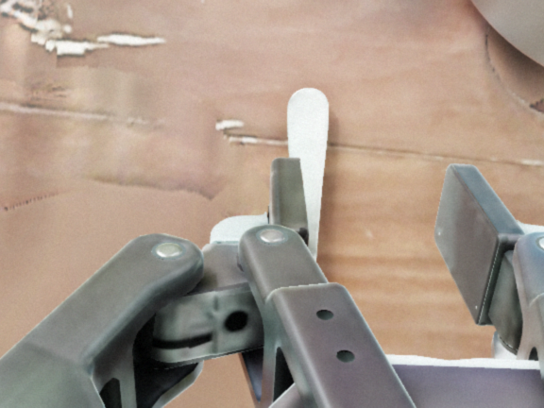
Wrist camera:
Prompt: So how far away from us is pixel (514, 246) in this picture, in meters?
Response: 0.135

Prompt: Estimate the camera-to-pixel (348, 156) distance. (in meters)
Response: 0.220

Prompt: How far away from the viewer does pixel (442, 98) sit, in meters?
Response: 0.222

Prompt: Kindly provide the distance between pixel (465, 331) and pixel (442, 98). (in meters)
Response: 0.074

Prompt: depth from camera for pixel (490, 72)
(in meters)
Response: 0.223

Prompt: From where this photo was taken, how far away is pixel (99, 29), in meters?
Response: 0.219

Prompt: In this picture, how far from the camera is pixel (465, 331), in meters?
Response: 0.219

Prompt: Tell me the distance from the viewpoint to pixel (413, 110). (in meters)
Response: 0.222

